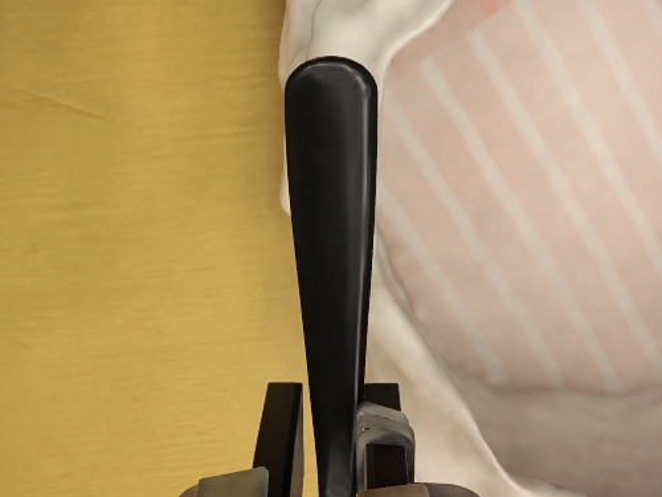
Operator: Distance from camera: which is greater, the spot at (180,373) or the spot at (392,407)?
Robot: spot at (180,373)
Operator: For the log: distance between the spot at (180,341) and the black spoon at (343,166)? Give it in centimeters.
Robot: 27.9
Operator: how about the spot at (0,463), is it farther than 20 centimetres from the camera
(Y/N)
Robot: Y
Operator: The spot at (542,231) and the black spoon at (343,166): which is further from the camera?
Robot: spot at (542,231)
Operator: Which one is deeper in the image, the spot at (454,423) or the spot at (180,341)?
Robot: spot at (180,341)
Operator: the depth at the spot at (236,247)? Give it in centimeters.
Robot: 39.5
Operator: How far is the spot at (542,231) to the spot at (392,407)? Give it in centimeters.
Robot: 24.2
